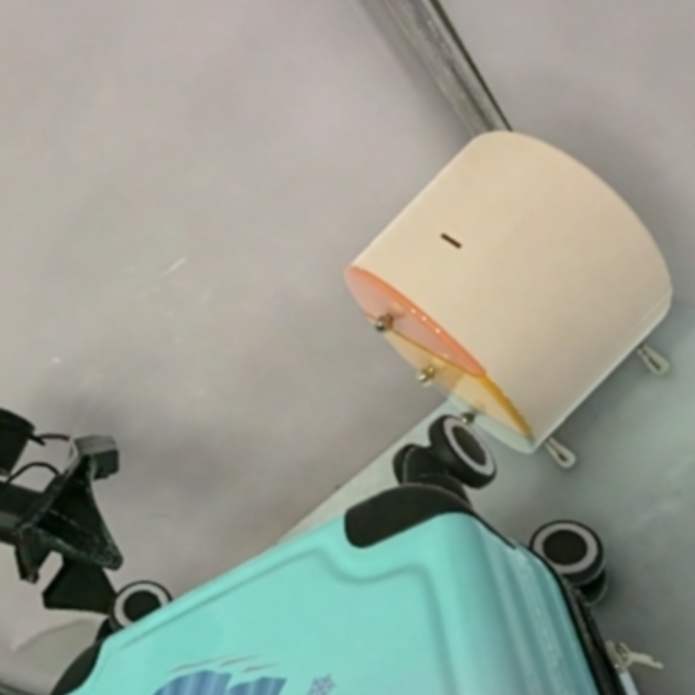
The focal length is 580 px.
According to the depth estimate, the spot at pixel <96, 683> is 38.7 centimeters from the camera.
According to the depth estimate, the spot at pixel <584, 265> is 45.2 centimeters from the camera.
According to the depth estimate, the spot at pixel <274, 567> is 34.8 centimeters from the camera.
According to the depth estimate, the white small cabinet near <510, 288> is 44.7 centimeters from the camera.
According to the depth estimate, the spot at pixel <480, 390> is 46.8 centimeters from the camera.
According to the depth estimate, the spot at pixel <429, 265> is 46.3 centimeters from the camera.
